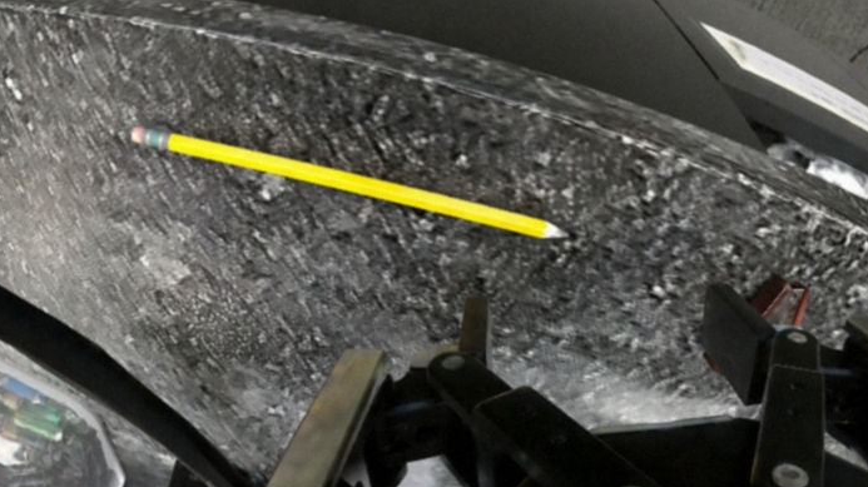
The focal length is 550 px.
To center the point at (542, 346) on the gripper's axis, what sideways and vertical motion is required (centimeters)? 0.8 cm left, then 5.9 cm down
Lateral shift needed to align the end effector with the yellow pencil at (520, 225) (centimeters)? 2.2 cm left
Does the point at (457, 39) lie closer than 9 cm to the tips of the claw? no
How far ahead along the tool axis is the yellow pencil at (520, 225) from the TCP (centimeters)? approximately 4.7 cm
